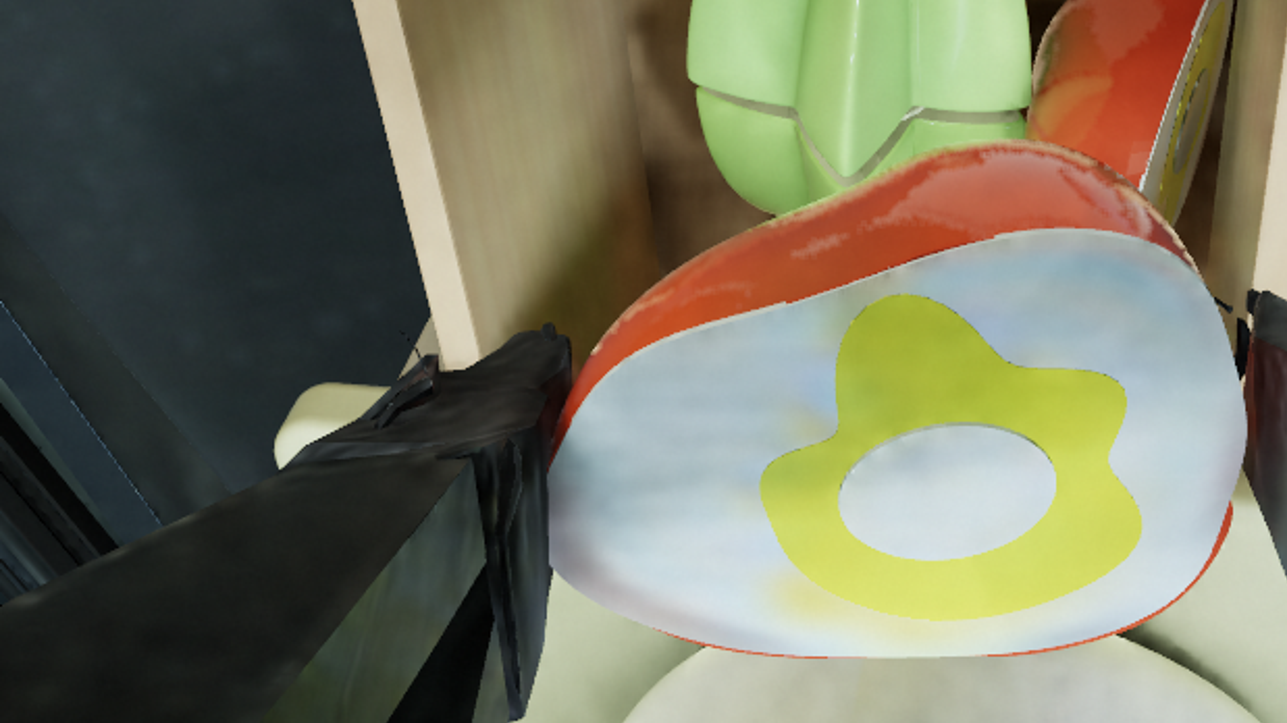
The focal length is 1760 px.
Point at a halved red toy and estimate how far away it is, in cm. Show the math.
Location: (716, 476)
Opposite edges: (565, 404), (1243, 393)
Size in the image = √((1243 - 565)² + (404 - 393)²) = 678 px
Real size ≈ 4.8 cm
Depth = focal length × real size / size in the image = 1760 × 4.8 / 678 = 12.5 cm
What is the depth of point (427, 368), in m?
0.12
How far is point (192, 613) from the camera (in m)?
0.09
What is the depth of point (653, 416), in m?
0.12
